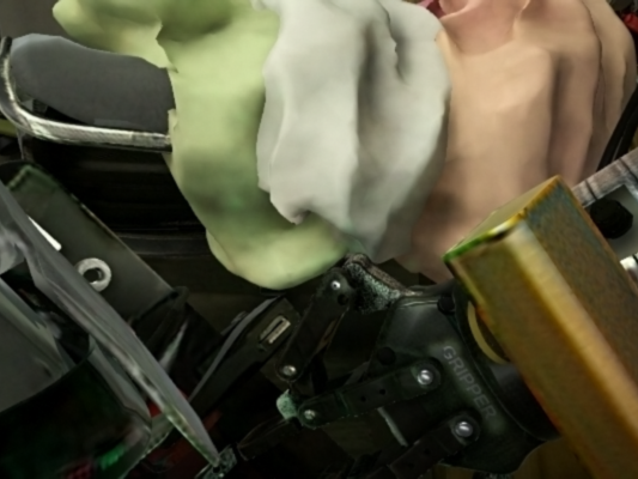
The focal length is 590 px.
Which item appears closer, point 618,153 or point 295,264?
point 618,153

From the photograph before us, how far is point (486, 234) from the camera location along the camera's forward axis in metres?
0.131

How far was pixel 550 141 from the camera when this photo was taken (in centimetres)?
30.0

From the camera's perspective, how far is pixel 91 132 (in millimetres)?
284

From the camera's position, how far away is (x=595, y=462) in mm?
137

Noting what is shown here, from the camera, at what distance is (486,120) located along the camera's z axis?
0.303 meters

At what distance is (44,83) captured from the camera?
279 mm

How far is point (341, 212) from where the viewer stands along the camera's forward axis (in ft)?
0.946

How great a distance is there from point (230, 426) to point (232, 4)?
232 mm

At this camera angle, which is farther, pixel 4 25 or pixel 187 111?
pixel 4 25

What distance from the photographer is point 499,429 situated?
0.233 m

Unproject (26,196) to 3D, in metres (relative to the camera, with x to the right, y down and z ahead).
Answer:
(-0.163, -0.024, 0.335)

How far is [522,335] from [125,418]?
11.3 centimetres

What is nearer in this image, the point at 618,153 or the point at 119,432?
the point at 119,432

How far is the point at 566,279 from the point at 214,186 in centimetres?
21.3

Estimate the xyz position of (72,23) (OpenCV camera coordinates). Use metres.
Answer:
(-0.138, -0.121, 0.334)

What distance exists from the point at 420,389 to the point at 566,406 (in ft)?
0.326
